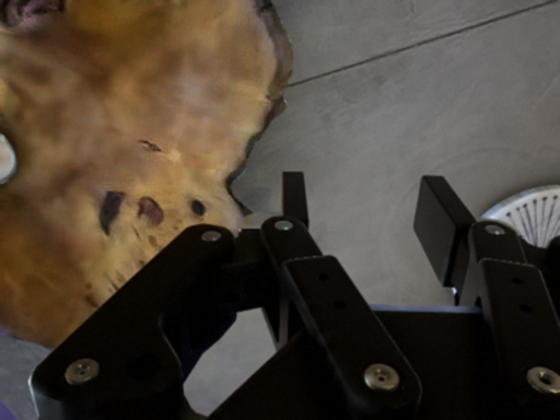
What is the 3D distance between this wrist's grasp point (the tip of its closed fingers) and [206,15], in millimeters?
91

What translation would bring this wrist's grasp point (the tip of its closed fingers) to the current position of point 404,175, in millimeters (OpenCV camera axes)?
(41, -15, 98)

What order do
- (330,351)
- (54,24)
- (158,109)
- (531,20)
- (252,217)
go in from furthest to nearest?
(531,20) → (158,109) → (54,24) → (252,217) → (330,351)

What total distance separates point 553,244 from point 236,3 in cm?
13.2

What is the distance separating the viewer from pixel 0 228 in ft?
0.763

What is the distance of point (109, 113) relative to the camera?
0.703 feet

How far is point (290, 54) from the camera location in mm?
180

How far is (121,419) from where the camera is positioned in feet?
0.254

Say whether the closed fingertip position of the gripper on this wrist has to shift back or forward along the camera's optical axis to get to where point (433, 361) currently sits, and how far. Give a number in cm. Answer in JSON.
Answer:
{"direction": "back", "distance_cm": 8.5}

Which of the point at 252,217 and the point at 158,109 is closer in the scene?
the point at 252,217

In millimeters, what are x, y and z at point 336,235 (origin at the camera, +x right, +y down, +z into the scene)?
(33, 15, 285)

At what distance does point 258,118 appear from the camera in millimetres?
193

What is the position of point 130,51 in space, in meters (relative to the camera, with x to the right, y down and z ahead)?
(-0.061, -0.065, 0.199)

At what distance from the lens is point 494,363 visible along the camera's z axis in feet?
0.269

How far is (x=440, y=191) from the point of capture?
153 mm

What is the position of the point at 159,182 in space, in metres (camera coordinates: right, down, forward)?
(-0.054, -0.012, 0.217)

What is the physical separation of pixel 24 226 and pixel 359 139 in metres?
0.174

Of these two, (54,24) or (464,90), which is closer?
(54,24)

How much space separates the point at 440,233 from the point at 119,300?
95mm

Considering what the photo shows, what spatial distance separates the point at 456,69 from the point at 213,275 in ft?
0.609

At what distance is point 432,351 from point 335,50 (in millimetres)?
177

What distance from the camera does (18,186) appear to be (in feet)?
0.769

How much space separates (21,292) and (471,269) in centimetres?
20.6

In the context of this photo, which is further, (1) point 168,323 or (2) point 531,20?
(2) point 531,20

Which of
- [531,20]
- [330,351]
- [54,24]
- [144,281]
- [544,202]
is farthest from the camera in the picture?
[544,202]

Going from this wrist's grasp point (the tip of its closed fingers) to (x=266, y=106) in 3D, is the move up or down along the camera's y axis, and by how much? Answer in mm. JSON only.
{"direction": "up", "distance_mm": 36}

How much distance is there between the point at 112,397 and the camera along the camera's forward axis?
0.075 metres
